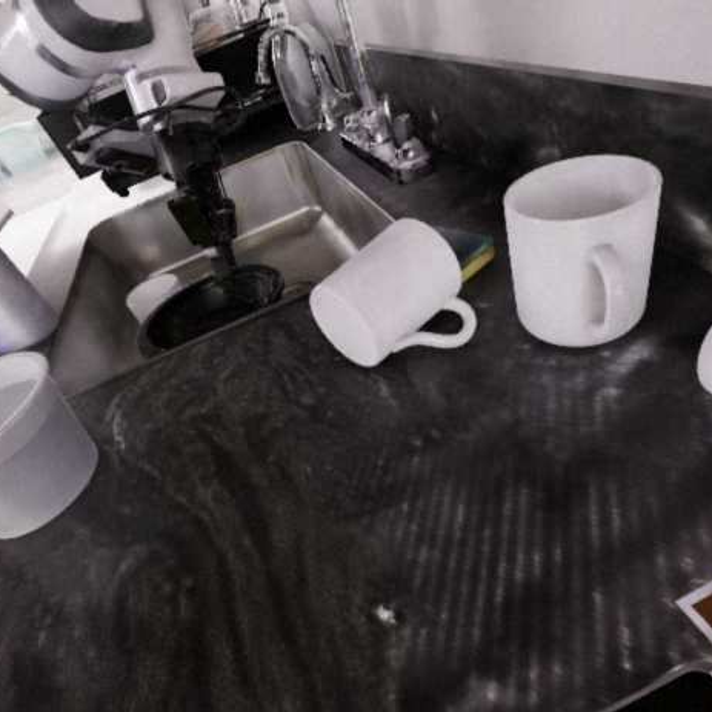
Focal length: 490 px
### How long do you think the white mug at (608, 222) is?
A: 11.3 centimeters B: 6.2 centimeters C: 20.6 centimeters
A

